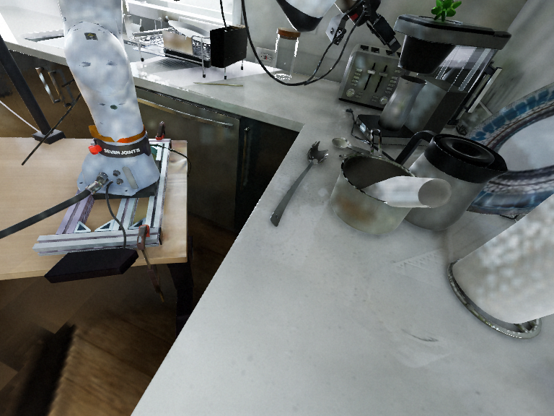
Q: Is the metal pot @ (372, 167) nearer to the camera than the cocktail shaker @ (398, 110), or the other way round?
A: It looks like the metal pot is nearer.
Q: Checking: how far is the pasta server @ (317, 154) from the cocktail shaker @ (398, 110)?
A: Roughly 33.7 centimeters in a straight line.
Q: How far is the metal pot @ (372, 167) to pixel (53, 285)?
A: Close to 161.9 centimeters.
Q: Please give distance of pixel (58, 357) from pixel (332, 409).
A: Around 129.4 centimeters.
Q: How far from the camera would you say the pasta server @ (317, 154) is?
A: I'd estimate 72.8 centimeters.
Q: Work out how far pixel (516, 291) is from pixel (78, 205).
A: They're about 96.6 centimeters apart.
